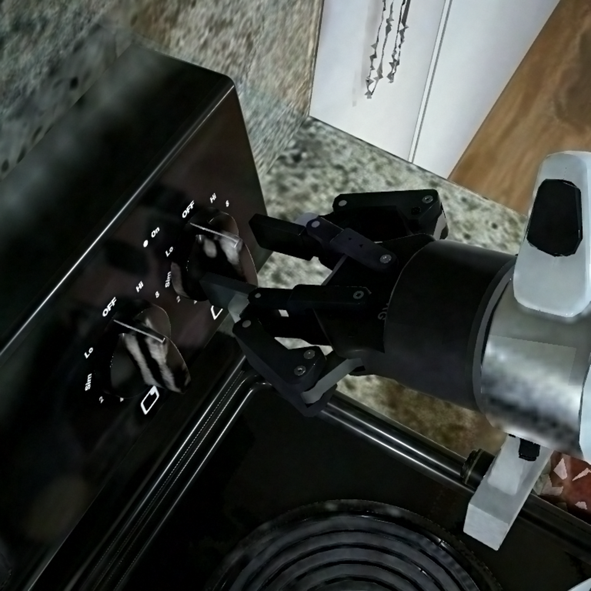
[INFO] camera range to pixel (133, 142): 55.4 cm.
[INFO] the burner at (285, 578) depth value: 71.2 cm.
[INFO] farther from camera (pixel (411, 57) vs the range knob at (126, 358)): Pixel (411, 57).
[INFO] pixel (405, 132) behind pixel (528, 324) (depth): 107.5 cm.
